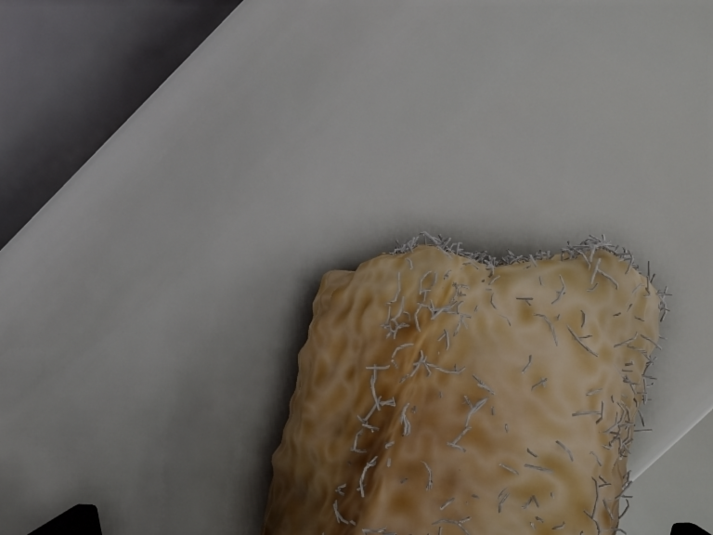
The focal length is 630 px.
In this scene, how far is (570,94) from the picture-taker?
117 millimetres

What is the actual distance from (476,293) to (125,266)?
0.068 metres

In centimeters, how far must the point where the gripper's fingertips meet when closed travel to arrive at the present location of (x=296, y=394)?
2.8

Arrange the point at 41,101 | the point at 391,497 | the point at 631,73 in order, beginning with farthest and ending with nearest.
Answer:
the point at 41,101 → the point at 631,73 → the point at 391,497

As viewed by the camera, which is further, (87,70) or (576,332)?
(87,70)

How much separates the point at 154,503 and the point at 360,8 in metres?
0.103

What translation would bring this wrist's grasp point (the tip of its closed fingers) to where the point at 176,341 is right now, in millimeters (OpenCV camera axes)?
(-39, -31, 20)

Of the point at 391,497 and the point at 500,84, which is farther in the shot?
the point at 500,84

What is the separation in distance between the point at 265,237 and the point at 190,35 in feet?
0.347

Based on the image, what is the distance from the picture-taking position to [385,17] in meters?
0.116

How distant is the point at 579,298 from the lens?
0.282 ft

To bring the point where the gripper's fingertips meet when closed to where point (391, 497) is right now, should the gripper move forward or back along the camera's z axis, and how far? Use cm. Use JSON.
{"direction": "back", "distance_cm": 2.0}

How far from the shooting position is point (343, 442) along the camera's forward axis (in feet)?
0.300

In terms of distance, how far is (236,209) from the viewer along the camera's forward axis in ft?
0.398

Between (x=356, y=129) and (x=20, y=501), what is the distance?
100 mm

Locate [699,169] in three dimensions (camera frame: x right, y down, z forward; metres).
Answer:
(0.064, -0.018, 0.117)

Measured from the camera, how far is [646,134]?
11.7 cm

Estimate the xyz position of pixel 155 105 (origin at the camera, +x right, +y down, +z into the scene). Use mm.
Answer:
(-36, -29, 113)

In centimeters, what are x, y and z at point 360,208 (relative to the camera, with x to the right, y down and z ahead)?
(0.1, -1.1, 12.0)

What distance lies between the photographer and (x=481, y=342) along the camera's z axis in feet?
0.286

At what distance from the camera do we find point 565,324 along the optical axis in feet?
0.280

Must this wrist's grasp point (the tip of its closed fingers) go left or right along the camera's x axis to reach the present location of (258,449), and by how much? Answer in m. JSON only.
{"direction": "left", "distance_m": 0.023}

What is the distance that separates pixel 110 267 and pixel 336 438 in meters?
0.057

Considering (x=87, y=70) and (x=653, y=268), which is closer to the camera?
(x=653, y=268)

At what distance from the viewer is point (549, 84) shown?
0.118 meters

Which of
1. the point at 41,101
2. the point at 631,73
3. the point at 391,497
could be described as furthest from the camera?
the point at 41,101

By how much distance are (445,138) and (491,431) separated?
58 mm
